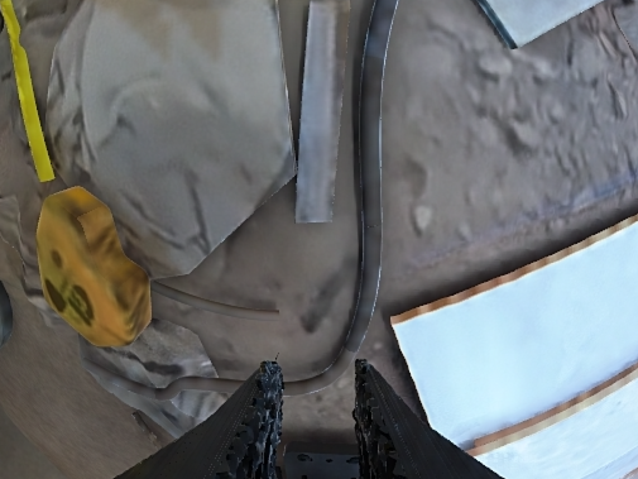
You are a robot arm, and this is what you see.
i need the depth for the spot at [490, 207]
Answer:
about 15.8 cm
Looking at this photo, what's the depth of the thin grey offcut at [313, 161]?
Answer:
about 14.8 cm
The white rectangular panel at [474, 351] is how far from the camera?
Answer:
about 17.0 cm
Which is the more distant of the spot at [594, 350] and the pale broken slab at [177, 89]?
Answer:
the spot at [594, 350]
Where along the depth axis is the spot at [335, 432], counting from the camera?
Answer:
about 23.2 cm
